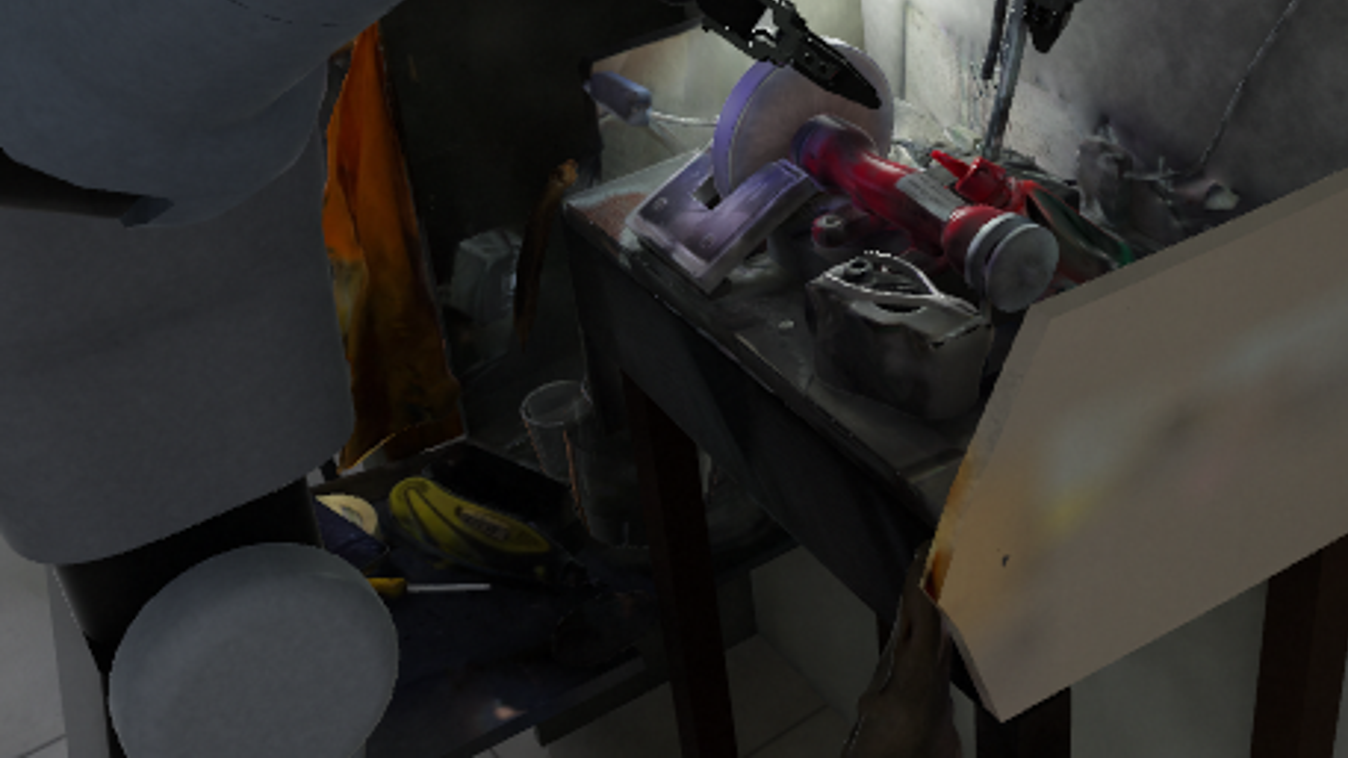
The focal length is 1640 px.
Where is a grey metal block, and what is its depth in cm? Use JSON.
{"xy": [912, 361], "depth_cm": 94.4}
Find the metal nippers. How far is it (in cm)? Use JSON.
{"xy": [945, 305], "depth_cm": 93.8}
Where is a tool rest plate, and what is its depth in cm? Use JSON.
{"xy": [712, 237], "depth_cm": 108.7}
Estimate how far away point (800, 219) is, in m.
1.109
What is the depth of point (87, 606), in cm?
84.5
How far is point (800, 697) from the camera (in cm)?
196.5
